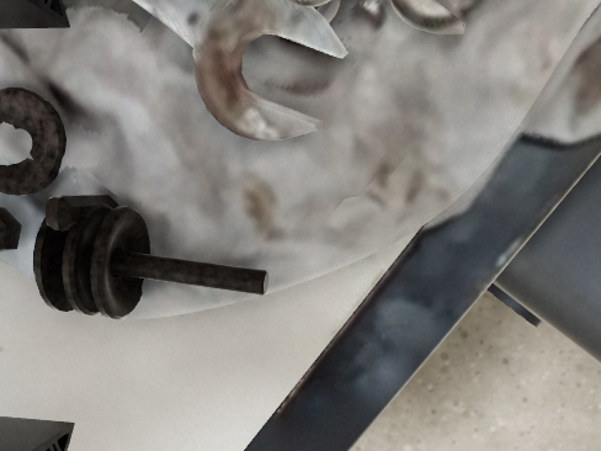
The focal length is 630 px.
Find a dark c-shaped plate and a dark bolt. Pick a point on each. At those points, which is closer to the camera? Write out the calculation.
Dark c-shaped plate: pixel (31, 120), depth ≈ 19.3 cm
Dark bolt: pixel (102, 248), depth ≈ 16.5 cm
Comparison: 16.5 < 19.3
Closer: dark bolt
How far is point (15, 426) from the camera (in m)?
0.157
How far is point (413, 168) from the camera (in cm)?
17.6
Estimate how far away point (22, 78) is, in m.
0.194
